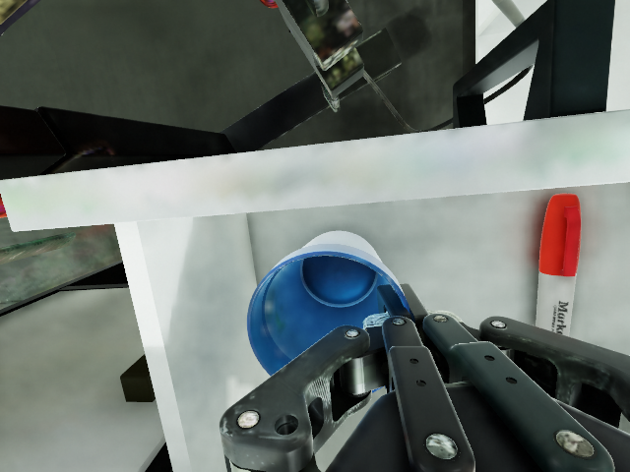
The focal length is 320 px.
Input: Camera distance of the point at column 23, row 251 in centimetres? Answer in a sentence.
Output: The camera sees the point at column 23, row 251 at a depth of 28.9 cm.
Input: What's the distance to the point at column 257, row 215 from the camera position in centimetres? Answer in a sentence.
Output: The point at column 257, row 215 lies at roughly 24.2 cm from the camera.
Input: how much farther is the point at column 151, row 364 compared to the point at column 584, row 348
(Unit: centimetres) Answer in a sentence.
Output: The depth of the point at column 151, row 364 exceeds that of the point at column 584, row 348 by 4.5 cm.
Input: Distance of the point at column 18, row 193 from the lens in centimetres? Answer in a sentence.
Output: Relative to the camera, the point at column 18, row 193 sits at a depth of 9.7 cm.
